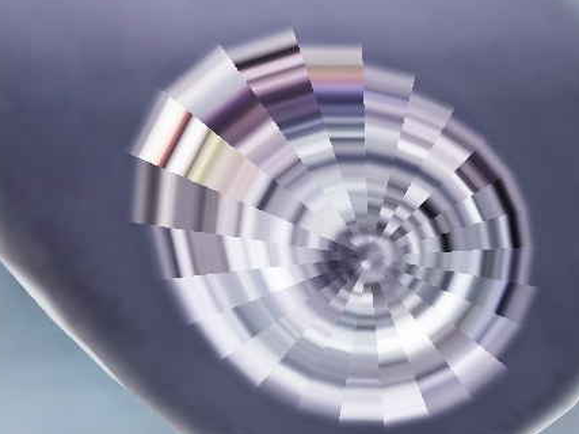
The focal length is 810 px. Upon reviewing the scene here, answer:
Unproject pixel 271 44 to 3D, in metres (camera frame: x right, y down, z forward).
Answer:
(-0.001, -0.014, 0.064)

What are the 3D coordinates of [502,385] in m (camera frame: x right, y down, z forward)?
(0.019, 0.015, 0.073)

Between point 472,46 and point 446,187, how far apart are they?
12 mm

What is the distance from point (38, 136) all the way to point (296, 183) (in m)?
0.02

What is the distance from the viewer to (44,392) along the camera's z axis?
0.13 metres

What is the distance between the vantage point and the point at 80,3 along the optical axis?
6.5cm

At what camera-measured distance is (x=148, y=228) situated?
0.224 feet

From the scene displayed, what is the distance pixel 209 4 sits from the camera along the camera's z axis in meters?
0.06

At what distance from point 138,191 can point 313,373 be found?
0.073 ft

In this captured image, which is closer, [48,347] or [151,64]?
[151,64]

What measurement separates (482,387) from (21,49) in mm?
50

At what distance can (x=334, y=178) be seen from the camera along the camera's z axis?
6.7 centimetres

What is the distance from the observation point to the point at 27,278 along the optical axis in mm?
80

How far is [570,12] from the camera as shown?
67 mm

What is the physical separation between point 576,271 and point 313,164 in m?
0.03

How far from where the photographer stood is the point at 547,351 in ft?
0.24

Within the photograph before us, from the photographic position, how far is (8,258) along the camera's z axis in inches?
3.13

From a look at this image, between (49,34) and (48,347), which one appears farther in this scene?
(48,347)

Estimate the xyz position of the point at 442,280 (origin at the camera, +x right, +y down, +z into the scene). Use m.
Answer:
(0.013, 0.005, 0.070)
